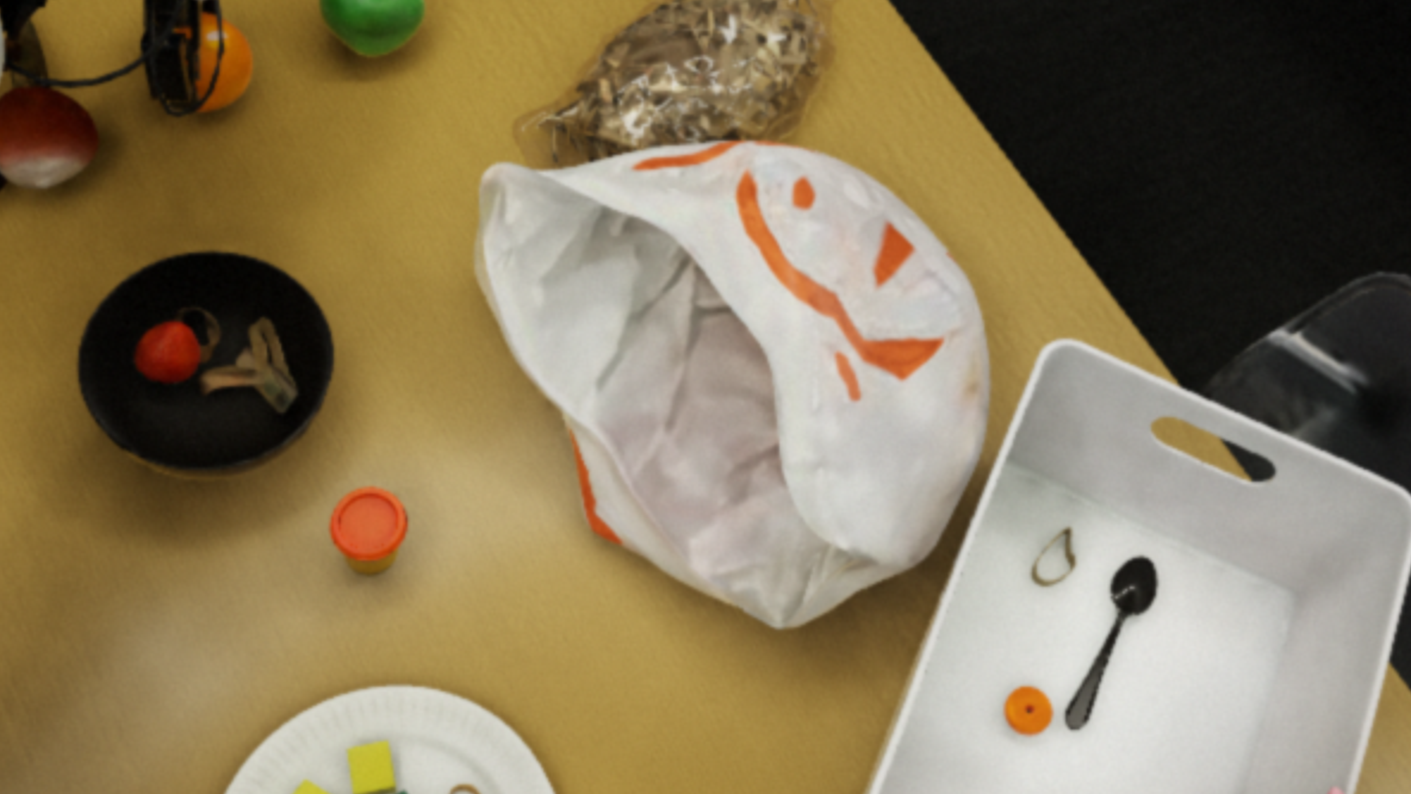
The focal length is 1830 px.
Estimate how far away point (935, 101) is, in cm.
155.4
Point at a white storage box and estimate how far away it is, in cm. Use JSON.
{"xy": [1240, 575], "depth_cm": 139.8}
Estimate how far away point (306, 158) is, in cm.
143.4
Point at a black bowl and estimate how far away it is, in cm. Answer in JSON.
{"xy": [208, 425], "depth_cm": 131.8}
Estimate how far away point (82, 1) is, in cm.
146.5
